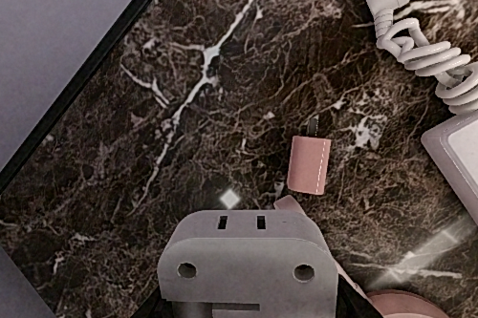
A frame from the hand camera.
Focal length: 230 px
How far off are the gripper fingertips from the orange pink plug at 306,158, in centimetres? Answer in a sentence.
The distance separating the orange pink plug at 306,158 from the fingertips is 10.6 centimetres.
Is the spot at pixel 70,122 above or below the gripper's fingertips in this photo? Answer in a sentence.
The spot at pixel 70,122 appears above the gripper's fingertips in the photo.
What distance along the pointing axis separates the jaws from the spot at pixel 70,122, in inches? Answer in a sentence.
Depth-wise, along the approach, the spot at pixel 70,122 lies in front of the fingers by 7.3 inches.
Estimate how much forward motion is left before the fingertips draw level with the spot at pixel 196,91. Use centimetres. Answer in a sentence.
The gripper's remaining advance to be level with the spot at pixel 196,91 is 17.2 centimetres.
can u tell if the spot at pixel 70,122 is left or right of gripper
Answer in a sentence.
The side of the gripper that the spot at pixel 70,122 is on is the left.
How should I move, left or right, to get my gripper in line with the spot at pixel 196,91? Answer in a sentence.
In the photo, the spot at pixel 196,91 is found to the left of the gripper.
